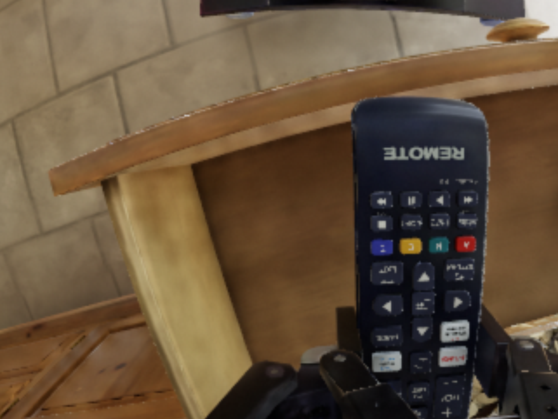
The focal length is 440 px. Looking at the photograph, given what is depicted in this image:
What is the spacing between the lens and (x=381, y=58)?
88.3 cm

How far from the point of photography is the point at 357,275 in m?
0.139

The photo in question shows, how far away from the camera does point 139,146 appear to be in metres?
0.195

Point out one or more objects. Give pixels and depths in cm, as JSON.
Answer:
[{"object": "remote control", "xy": [407, 285], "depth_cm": 13.6}]

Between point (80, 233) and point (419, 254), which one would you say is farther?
point (80, 233)

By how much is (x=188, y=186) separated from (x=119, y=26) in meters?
0.798

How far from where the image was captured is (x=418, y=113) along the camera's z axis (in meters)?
0.129

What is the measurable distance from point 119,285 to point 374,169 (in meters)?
1.008

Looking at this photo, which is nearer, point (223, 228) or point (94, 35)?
point (223, 228)

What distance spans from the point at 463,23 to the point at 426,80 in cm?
82.7

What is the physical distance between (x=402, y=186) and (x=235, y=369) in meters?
0.225

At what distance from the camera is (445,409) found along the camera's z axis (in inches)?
5.60

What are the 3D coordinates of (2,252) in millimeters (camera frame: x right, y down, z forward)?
(-760, 91, 1050)

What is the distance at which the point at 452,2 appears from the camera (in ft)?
2.332

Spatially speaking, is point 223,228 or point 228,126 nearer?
point 228,126

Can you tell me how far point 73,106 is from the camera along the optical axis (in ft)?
3.174

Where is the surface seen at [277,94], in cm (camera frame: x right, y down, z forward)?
(-0.2, -4.9, 18.5)

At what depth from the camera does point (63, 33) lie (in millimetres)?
942
